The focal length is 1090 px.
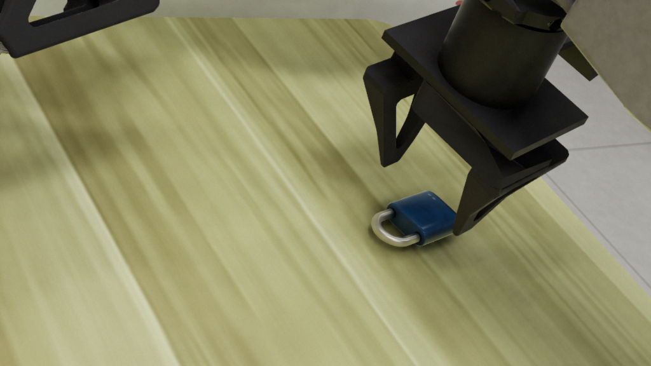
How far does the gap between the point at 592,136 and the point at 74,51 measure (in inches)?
75.23

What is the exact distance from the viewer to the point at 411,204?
0.671 m

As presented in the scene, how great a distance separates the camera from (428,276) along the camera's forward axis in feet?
2.113

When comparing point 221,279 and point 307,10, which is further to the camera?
point 307,10

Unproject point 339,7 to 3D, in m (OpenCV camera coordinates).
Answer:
(0.011, -0.146, 0.903)

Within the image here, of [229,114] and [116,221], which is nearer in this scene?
[116,221]

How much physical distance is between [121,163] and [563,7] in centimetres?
27.0

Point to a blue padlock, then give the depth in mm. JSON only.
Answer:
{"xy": [438, 219], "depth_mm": 668}

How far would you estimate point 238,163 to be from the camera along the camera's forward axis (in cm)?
66.9

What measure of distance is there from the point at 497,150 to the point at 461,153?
0.020 m

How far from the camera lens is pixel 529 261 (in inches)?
27.13

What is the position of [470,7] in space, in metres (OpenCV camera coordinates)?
(0.074, -0.089, 0.552)

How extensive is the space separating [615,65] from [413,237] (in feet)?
0.679

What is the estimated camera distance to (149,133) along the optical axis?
26.12 inches

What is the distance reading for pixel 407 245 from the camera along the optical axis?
0.649 m

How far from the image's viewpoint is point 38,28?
1.548 ft

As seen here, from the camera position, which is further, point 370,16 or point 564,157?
point 370,16

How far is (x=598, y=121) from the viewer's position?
99.31 inches
